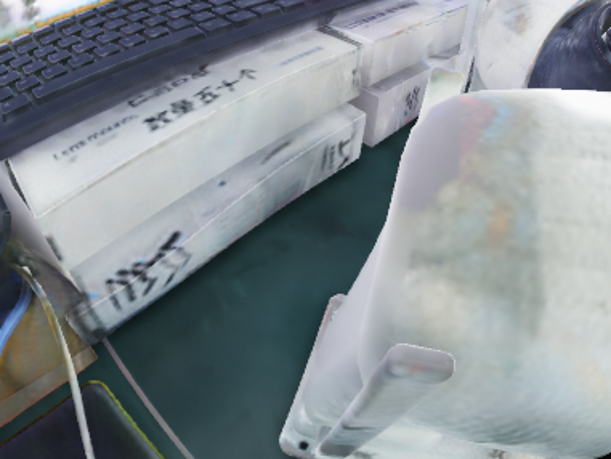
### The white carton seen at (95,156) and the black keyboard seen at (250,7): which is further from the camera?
The black keyboard.

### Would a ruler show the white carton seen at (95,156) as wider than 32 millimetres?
Yep.

